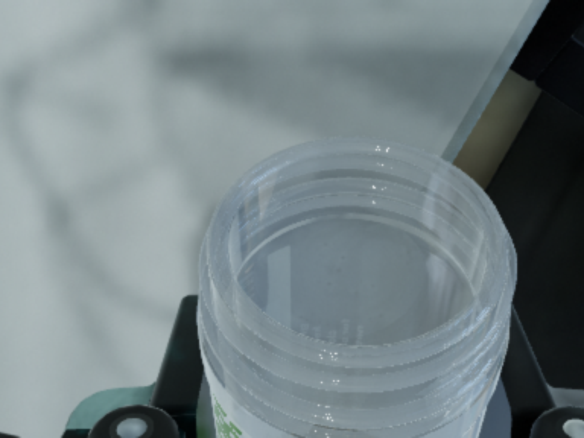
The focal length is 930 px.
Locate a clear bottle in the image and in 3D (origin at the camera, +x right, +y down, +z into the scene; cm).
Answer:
[393,239], at (1.8, 0.4, 16.2)

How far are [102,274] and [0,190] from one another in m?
0.04

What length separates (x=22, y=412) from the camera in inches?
11.16

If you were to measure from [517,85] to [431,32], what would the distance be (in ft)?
3.15

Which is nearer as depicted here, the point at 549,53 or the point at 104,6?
the point at 104,6

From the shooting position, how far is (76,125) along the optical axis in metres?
0.23

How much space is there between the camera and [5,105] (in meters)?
0.23

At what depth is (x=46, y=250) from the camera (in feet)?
0.83

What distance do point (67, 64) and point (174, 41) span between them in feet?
0.09

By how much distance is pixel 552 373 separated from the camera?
1355 millimetres

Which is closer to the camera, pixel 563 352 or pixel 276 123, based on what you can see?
pixel 276 123

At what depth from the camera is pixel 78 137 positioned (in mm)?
236

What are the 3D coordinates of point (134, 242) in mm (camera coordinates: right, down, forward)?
(-42, 6, 252)

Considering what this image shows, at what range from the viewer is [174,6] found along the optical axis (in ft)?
0.72

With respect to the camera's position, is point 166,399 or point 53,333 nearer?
point 166,399

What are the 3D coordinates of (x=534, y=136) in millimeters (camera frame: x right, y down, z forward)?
(305, -104, 1163)

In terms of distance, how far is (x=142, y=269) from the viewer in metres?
0.26

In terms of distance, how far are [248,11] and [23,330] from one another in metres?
0.12
